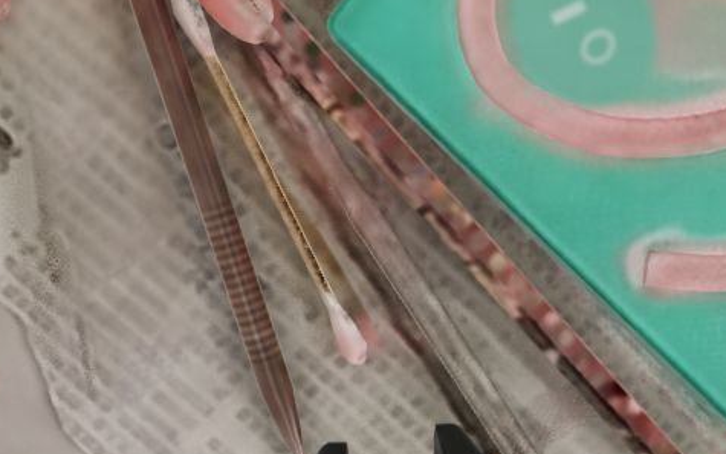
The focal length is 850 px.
How far off is the fine carver located at x=254, y=315 from whoever took this picture? Reply in plain English. -> The fine carver located at x=254, y=315 sits about 15.6 cm away.
What's the depth of the point at x=674, y=350 in this frame? Reply in plain English. -> Roughly 14.2 cm.
Give the 3D distance separating the point at x=434, y=308 and the point at x=674, y=350. Reply in plain English. -> Straight line: 4.2 cm.
